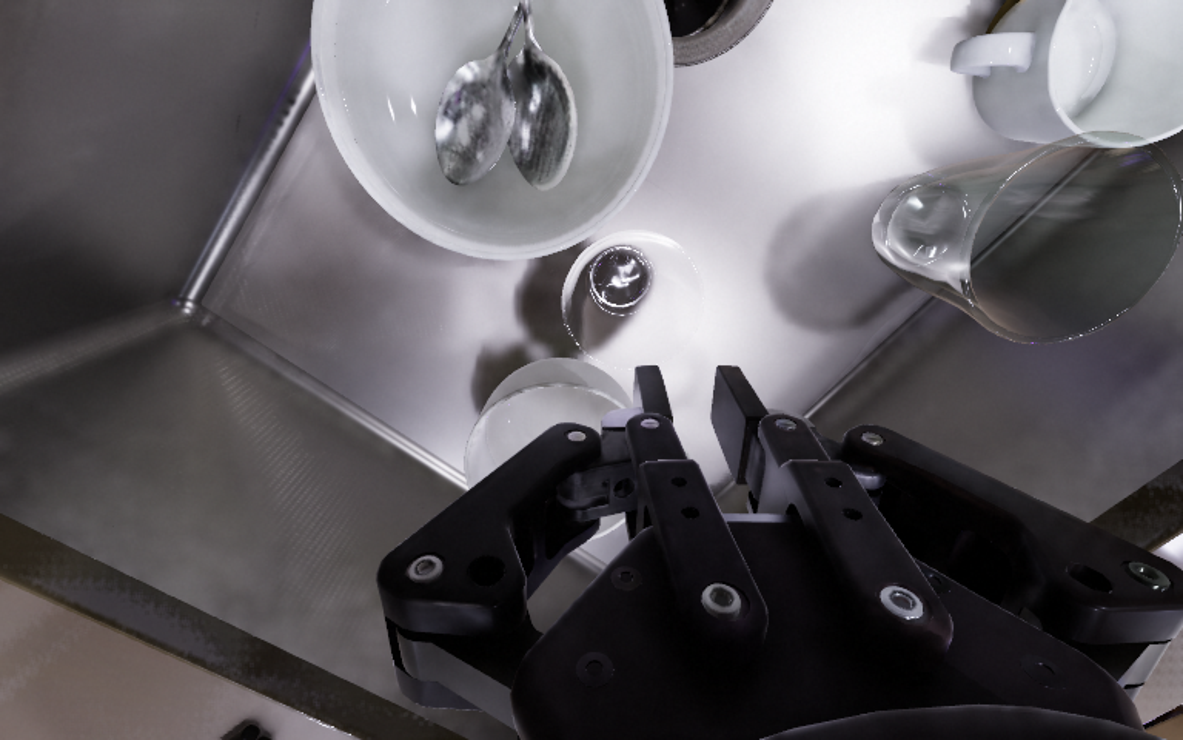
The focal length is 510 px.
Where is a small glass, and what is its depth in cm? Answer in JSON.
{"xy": [624, 279], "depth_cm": 32.6}
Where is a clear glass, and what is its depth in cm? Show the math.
Location: (961, 244)
Opposite edges: (1014, 152), (1058, 341)
Apparent size = √((1058 − 1014)² + (341 − 152)²) = 194 px
Physical size ≈ 8.6 cm
Depth = focal length × physical size / apparent size = 510 × 8.6 / 194 = 22.6 cm
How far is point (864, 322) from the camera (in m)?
0.346
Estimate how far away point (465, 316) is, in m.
0.345
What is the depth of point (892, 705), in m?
0.065
